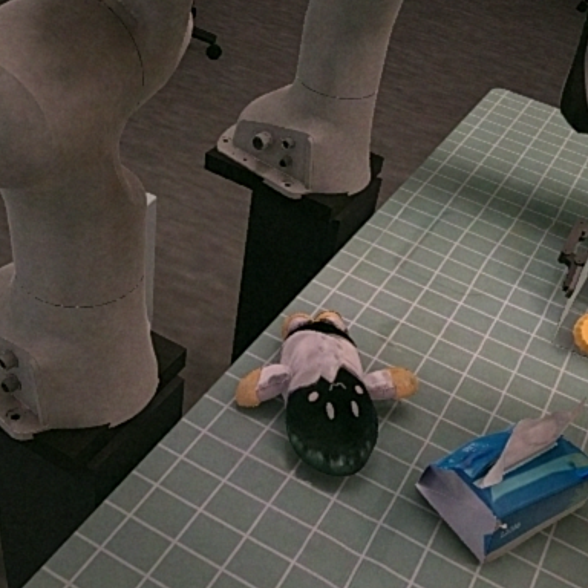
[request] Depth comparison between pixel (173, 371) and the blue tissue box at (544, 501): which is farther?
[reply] pixel (173, 371)
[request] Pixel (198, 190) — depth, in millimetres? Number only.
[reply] 2376
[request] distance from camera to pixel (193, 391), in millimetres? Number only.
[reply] 1790
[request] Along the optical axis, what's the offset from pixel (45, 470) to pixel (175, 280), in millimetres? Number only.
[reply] 1262
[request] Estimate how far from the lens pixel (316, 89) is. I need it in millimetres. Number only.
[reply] 1026
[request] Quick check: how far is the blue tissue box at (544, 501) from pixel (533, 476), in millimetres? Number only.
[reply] 22
